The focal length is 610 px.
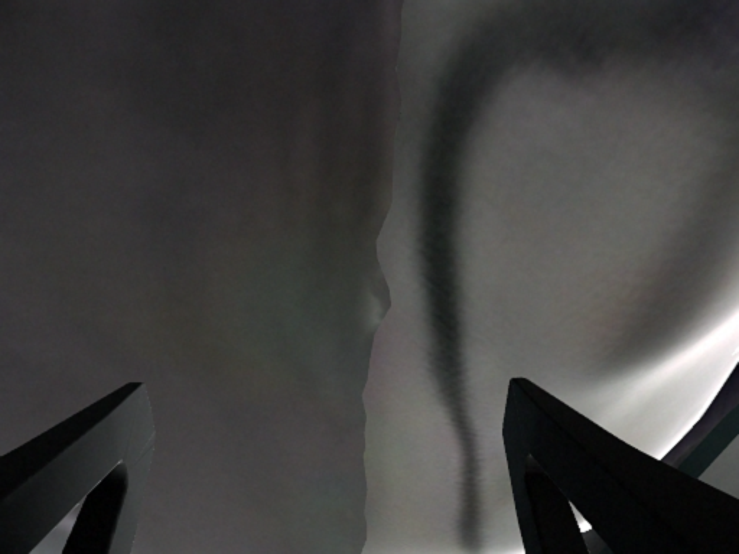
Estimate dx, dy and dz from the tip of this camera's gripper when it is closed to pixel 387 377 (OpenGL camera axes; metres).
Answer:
(0.013, -0.006, -0.068)

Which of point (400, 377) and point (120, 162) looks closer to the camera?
point (120, 162)

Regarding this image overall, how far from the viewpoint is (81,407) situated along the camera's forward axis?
19.5 centimetres

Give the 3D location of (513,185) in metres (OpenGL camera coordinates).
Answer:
(0.031, 0.020, -0.132)

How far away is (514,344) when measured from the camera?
0.510ft

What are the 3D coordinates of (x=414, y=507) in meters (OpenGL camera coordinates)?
(0.018, -0.090, -0.238)

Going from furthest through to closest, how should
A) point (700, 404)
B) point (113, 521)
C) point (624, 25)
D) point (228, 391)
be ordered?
point (700, 404) > point (228, 391) > point (624, 25) > point (113, 521)

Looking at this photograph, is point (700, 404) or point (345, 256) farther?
point (700, 404)

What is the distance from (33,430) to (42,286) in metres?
0.075

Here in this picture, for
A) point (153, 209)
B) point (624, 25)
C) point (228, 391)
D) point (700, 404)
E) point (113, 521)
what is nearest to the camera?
point (113, 521)

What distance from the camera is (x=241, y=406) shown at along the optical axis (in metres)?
0.181

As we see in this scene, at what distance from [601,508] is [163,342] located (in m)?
0.122

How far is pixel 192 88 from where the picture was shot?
13.1 cm

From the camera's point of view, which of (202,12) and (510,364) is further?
(510,364)

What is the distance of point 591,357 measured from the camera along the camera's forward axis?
156 millimetres

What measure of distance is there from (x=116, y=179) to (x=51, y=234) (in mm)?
23

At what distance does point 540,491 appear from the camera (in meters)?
0.104

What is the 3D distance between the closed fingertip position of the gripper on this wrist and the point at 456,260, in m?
0.049

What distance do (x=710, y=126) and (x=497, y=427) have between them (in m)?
0.112

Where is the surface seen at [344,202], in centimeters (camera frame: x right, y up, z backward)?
(-0.6, 1.6, -13.4)

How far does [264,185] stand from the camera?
0.450 ft

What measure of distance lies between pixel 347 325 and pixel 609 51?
0.273 ft

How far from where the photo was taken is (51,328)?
0.546 feet

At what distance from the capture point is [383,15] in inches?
4.66

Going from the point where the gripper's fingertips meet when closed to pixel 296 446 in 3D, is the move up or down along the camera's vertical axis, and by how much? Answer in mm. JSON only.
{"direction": "down", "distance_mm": 29}

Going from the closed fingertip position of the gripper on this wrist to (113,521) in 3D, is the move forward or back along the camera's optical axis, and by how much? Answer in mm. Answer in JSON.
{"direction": "back", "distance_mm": 18}

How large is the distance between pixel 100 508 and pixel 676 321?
0.454 feet
